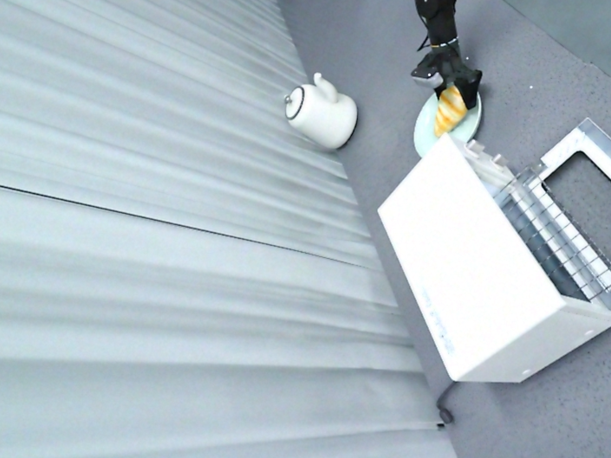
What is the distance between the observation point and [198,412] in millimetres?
596

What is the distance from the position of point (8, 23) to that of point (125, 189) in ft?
1.68

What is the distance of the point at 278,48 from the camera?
1833 mm

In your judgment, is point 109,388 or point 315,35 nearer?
point 109,388

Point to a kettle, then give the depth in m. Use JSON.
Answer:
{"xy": [319, 106], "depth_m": 1.263}

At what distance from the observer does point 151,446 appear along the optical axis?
553 mm

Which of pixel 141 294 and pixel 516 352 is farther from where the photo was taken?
pixel 141 294

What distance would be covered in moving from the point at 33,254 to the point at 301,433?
0.48 metres

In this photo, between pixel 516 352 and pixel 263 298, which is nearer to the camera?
pixel 516 352

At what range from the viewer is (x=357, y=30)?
1459 mm

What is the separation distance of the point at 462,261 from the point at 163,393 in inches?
18.14

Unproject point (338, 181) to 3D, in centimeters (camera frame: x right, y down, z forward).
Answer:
(11.0, -15.2, 136.1)

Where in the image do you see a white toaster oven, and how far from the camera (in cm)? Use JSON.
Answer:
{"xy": [476, 248], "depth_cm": 60.3}

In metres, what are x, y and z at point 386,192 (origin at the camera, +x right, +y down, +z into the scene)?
(0.222, -0.098, 1.133)

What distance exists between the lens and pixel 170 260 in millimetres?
781

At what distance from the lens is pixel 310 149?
142.7cm

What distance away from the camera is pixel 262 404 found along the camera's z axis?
0.65 metres

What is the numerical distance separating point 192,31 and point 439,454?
4.660ft

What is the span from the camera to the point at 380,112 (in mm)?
1236
